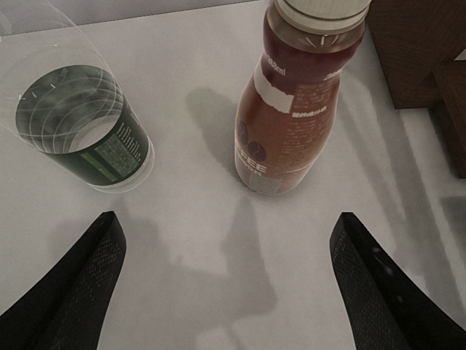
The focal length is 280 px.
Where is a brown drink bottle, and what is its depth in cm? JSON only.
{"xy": [294, 49], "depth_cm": 9.8}
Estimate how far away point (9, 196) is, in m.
0.224
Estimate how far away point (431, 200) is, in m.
0.224
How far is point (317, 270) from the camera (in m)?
0.204
